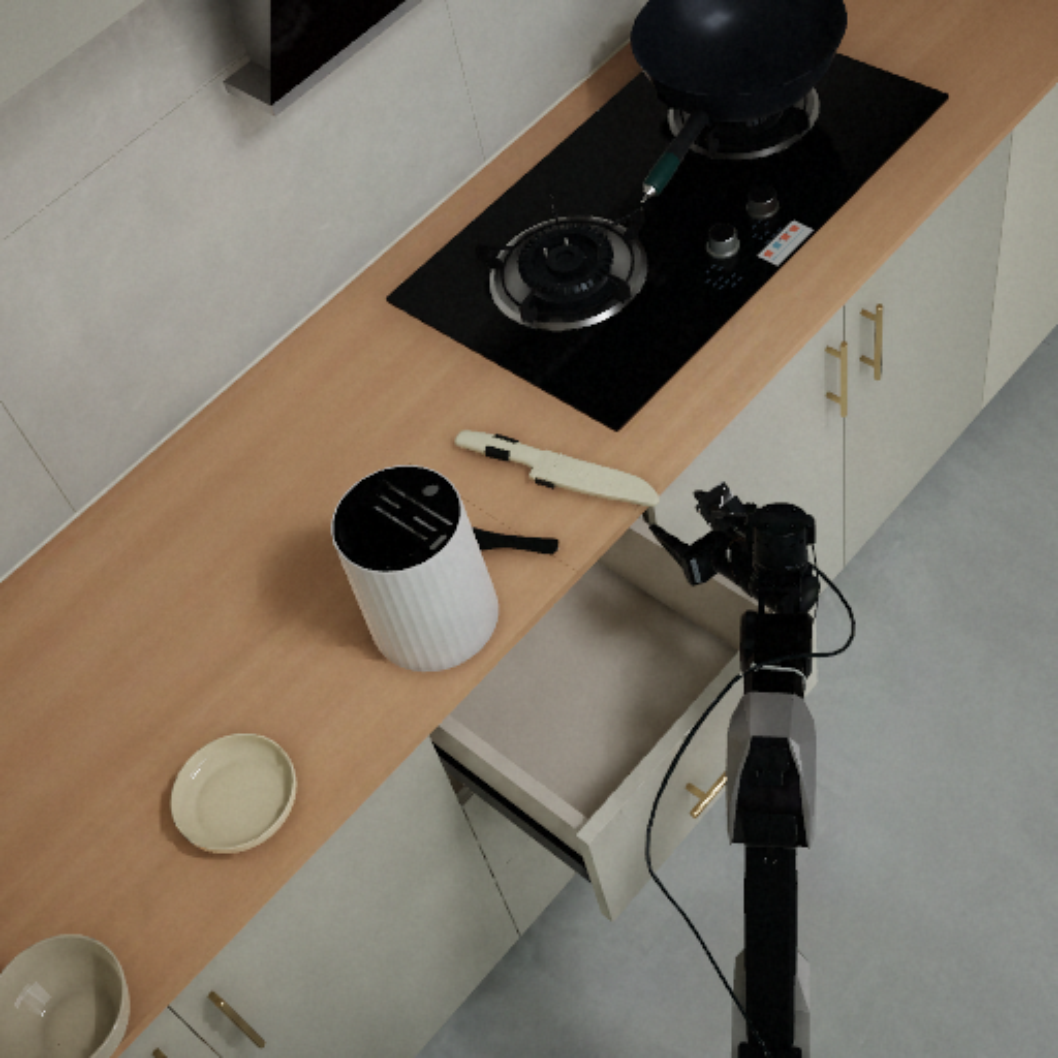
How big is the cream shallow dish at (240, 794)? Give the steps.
Physical size ≈ 13.8 cm
Edge pixels: (172, 793), (295, 793)
Apparent size = 295 − 172 = 123 px
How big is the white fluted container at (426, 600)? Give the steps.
Physical size ≈ 24.1 cm
Edge pixels: (379, 471), (451, 667)
Apparent size = √((451 − 379)² + (667 − 471)²) = 209 px
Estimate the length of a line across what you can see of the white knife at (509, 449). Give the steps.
Physical size ≈ 11.1 cm
Edge pixels: (456, 436), (539, 457)
Apparent size = √((539 − 456)² + (457 − 436)²) = 86 px
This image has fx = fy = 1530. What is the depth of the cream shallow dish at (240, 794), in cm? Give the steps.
Distance = focal length × physical size ÷ apparent size = 1530 × 13.8 ÷ 123 = 171.7 cm
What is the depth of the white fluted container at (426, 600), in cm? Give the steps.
Distance = focal length × physical size ÷ apparent size = 1530 × 24.1 ÷ 209 = 176.4 cm
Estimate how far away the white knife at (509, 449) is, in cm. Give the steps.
Distance = focal length × physical size ÷ apparent size = 1530 × 11.1 ÷ 86 = 197.5 cm
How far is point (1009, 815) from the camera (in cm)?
235.8
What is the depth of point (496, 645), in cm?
175.7
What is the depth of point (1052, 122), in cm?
229.9
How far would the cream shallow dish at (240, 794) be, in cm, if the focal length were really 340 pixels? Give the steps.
Distance = focal length × physical size ÷ apparent size = 340 × 13.8 ÷ 123 = 38.1 cm
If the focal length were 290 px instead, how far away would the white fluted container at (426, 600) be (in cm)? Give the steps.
Distance = focal length × physical size ÷ apparent size = 290 × 24.1 ÷ 209 = 33.4 cm
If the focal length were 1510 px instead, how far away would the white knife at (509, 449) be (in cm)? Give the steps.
Distance = focal length × physical size ÷ apparent size = 1510 × 11.1 ÷ 86 = 194.9 cm
